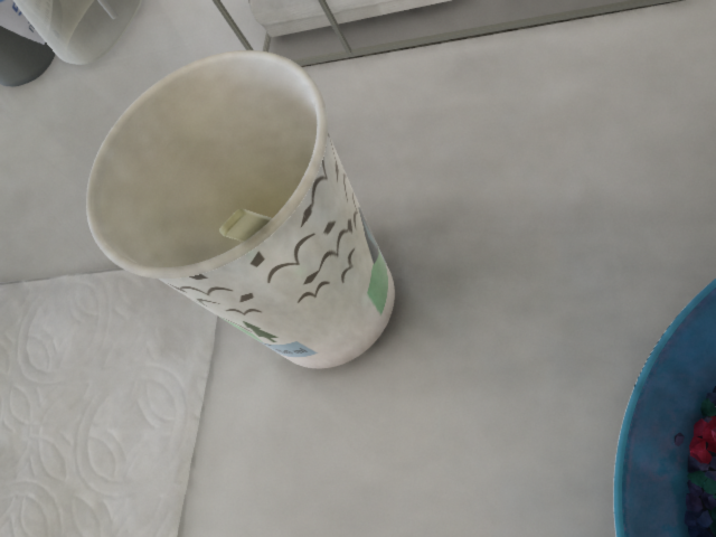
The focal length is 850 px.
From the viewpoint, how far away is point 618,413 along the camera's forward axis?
309 mm

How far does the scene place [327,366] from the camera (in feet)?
1.172

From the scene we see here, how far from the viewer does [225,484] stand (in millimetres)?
351

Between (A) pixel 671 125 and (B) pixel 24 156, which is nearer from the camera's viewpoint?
(A) pixel 671 125

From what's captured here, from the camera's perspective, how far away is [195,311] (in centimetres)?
39.5

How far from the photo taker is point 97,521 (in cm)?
36.3

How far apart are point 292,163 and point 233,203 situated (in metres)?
0.031

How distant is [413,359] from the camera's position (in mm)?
348

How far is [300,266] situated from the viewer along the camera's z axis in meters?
0.284

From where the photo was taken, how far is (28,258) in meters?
0.455

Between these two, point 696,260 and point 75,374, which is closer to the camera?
point 696,260

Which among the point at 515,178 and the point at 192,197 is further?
the point at 515,178

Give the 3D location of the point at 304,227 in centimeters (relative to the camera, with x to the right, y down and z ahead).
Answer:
(-1.7, -1.3, 27.3)

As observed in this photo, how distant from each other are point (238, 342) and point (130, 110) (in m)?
0.123

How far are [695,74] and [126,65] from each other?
1.035 ft

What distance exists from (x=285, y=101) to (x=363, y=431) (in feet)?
0.437

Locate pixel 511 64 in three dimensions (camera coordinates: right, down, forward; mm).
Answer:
(73, -96, 401)

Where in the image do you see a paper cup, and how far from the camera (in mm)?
(250, 131), 328 mm
